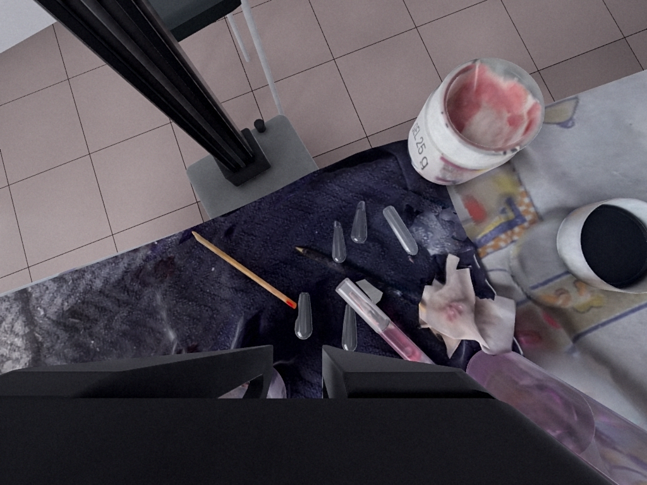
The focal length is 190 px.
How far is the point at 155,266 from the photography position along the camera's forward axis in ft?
0.493

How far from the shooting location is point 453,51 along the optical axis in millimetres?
960

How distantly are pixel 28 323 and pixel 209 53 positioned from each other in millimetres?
1409

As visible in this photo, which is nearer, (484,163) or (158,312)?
(484,163)

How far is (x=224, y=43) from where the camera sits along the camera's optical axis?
39.64 inches

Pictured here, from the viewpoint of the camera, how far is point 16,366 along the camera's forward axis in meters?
0.146

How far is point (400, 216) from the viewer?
5.75 inches

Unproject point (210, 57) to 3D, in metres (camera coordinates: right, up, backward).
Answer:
(-0.593, 0.975, -1.004)

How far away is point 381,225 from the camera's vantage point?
0.483 feet

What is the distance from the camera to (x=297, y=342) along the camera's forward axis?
0.456 ft

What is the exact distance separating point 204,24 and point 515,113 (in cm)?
78.3

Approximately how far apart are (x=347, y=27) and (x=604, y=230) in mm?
1399

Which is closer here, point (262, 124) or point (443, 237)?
point (443, 237)

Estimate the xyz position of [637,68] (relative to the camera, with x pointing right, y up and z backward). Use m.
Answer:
(1.513, 0.840, -0.921)

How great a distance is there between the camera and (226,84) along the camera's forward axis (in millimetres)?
989

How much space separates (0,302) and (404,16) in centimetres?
161.6

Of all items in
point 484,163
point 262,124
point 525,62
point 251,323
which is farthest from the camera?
point 525,62
